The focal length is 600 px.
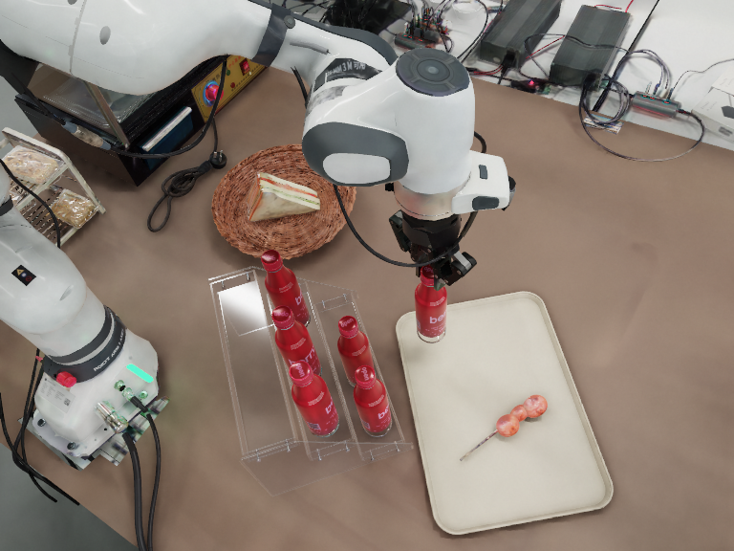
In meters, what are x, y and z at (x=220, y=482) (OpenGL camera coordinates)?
(-0.234, -0.330, -0.951)

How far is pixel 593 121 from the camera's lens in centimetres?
129.7

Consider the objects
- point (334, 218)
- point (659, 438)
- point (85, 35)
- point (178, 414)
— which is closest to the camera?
point (85, 35)

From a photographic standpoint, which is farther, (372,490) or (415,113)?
(372,490)

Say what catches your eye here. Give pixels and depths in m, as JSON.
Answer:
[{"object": "slatted rack", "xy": [43, 148], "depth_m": 1.180}, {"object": "red bottle", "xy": [316, 412], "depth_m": 0.811}, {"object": "sandwich", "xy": [277, 194], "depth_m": 1.149}]

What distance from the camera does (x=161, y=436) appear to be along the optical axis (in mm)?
1005

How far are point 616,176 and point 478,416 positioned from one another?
601mm

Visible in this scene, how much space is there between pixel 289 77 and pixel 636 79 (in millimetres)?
838

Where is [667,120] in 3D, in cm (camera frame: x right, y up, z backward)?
(66.1, 34.2, -131.1)

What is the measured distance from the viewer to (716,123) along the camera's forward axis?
125.9cm

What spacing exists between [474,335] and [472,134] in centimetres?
51.2

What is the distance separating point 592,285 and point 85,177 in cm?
113.3

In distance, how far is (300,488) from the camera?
3.061ft

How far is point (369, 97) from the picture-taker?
570 mm

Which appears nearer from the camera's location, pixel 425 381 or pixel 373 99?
pixel 373 99

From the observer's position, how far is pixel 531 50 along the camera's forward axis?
4.869 ft

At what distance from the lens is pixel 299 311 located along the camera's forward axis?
956mm

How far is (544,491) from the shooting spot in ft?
2.915
